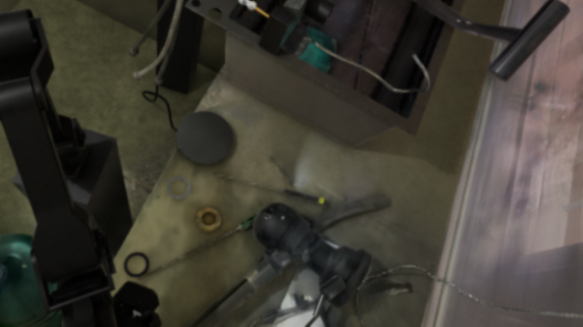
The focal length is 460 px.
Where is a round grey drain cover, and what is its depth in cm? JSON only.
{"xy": [203, 139], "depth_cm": 90.9}
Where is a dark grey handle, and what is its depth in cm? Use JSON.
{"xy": [526, 47], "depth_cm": 65.8}
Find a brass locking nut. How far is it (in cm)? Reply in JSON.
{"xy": [200, 222], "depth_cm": 85.1}
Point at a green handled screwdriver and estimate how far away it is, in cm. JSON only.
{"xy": [246, 223], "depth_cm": 86.4}
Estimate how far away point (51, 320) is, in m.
1.560
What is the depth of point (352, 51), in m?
1.084
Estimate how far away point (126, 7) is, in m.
2.149
